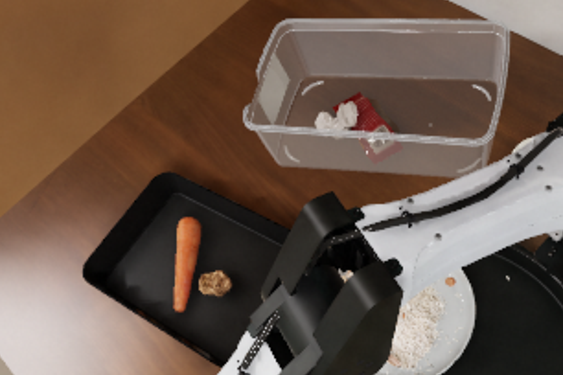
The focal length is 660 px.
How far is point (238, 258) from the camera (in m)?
0.86
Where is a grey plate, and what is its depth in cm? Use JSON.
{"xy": [429, 364], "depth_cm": 73.0}
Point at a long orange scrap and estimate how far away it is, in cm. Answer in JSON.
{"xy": [188, 250], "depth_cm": 84.9}
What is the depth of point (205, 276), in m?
0.83
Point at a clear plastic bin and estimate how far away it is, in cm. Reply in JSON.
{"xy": [390, 56], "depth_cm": 90.6}
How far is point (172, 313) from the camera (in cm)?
84.0
